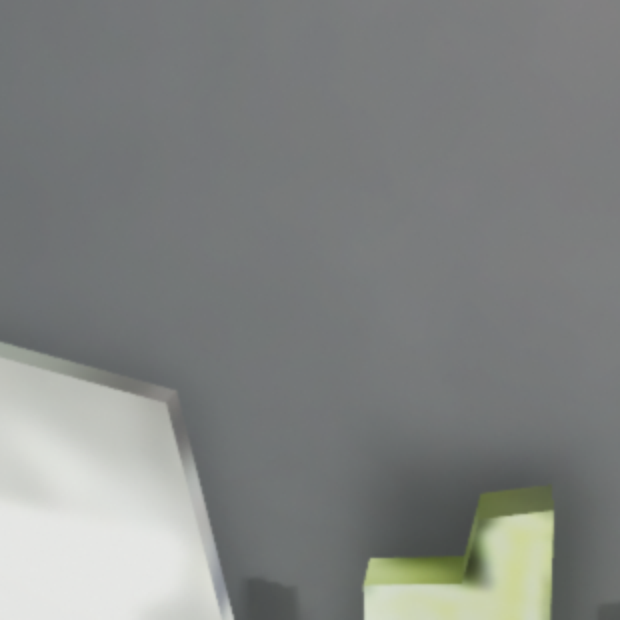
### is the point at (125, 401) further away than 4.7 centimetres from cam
yes

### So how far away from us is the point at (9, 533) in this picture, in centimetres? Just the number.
11.5

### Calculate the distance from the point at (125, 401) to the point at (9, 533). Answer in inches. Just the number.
1.1

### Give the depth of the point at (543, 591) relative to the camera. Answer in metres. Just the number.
0.096

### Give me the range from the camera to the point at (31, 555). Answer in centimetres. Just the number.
11.6

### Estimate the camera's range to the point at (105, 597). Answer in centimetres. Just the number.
11.6

